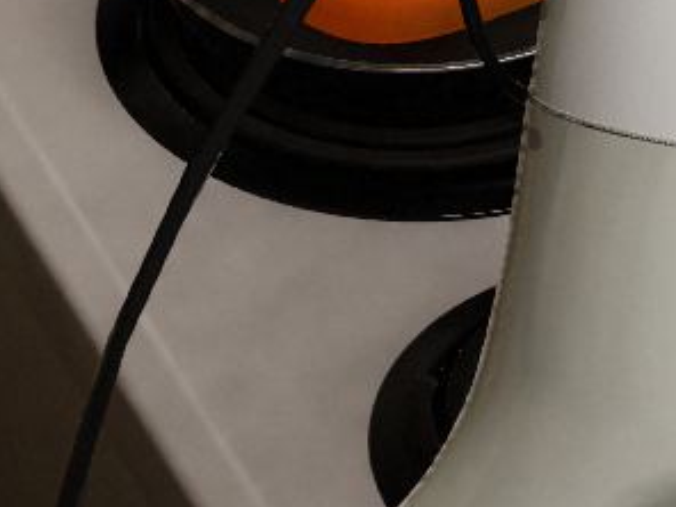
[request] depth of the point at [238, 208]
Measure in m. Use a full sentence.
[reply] From where the picture was taken, the point at [238, 208] is about 2.05 metres away.
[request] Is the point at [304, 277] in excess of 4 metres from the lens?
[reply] nope
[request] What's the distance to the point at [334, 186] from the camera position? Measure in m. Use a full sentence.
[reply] The point at [334, 186] appears at a camera distance of 2.05 metres.
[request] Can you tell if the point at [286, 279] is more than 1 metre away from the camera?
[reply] yep
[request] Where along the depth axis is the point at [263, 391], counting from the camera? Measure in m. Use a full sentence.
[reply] The depth of the point at [263, 391] is 1.97 metres.
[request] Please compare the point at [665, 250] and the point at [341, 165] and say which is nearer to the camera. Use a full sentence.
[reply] Looking at the point at [665, 250] and the point at [341, 165], the camera sits closer to the point at [665, 250].
